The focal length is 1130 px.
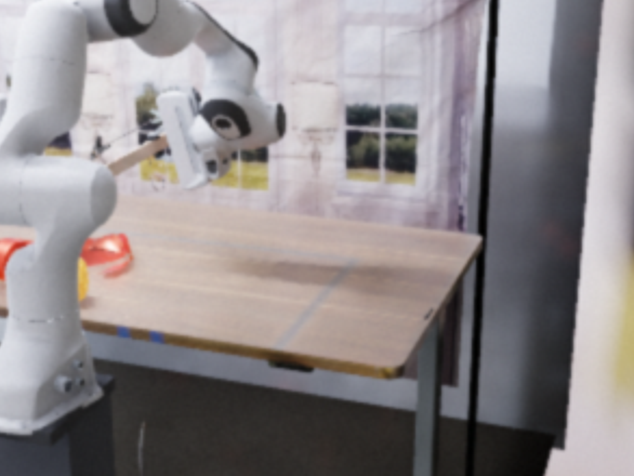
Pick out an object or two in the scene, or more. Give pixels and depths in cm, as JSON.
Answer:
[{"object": "red ribbon", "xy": [113, 241], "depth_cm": 247.4}]

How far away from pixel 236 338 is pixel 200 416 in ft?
5.22

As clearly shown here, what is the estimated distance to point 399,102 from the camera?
2586mm

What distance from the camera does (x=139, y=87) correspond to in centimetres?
276.4

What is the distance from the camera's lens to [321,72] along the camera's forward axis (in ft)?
8.57

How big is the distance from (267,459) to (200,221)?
96.1 centimetres

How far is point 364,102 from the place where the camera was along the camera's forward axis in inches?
102.61

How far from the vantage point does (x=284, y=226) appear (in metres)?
2.65

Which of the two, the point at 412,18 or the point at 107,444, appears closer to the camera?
the point at 107,444

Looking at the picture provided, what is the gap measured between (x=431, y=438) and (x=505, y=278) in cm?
109.0

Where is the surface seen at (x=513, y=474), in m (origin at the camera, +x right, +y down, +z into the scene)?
(0.564, 0.679, 3.270)

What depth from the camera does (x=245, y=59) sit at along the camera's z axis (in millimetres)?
2155

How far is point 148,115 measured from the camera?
2.79m

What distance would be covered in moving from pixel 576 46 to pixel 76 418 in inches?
75.40

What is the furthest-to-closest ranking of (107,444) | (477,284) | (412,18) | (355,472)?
(355,472) > (477,284) > (412,18) > (107,444)

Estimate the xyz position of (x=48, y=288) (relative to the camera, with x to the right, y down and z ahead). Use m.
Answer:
(-0.410, 0.078, 1.719)

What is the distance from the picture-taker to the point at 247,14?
2621mm

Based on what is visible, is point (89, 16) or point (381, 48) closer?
point (89, 16)
